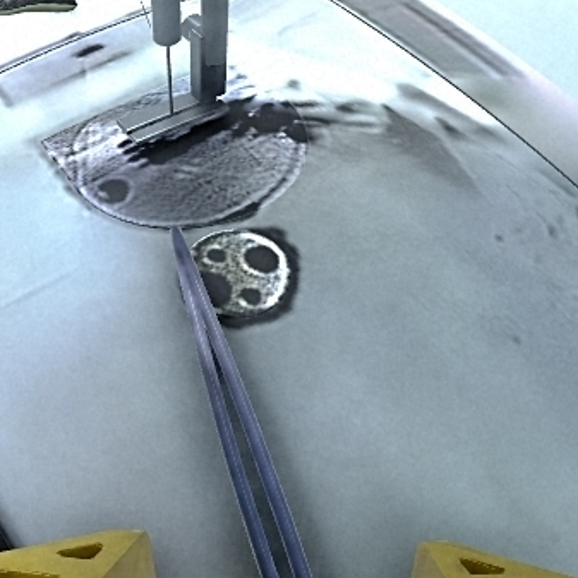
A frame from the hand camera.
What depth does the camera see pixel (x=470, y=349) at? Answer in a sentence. The z-distance from the camera to pixel (x=470, y=349) is 13.7 cm.
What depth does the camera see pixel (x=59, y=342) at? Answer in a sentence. The z-distance from the camera to pixel (x=59, y=342) is 12.9 cm.
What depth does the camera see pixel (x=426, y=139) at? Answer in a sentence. The z-distance from the camera to pixel (x=426, y=139) is 17.7 cm.
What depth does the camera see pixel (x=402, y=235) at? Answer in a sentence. The z-distance from the camera to pixel (x=402, y=235) is 15.5 cm.
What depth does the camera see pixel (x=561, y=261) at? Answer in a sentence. The z-distance from the camera to pixel (x=561, y=261) is 15.6 cm.
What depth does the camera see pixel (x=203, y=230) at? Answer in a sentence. The z-distance from the camera to pixel (x=203, y=230) is 15.0 cm.
